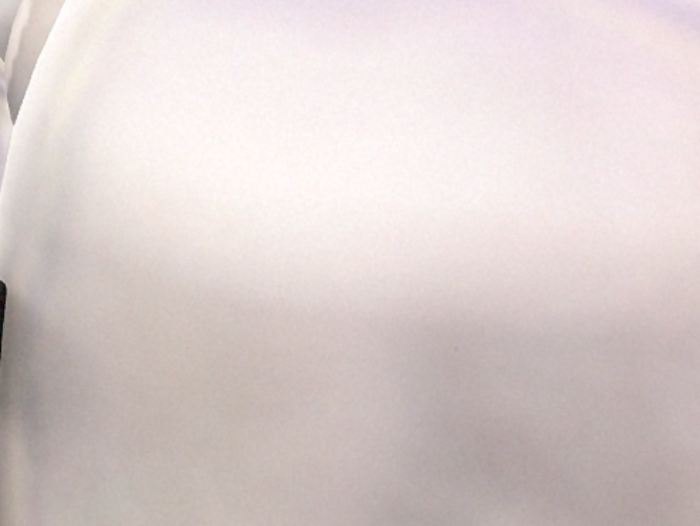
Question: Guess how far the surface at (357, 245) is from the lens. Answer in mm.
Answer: approx. 97 mm

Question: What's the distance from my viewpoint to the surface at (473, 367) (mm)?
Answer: approx. 95 mm

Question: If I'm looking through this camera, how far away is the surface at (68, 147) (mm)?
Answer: approx. 104 mm

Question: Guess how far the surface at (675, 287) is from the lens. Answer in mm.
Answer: approx. 94 mm

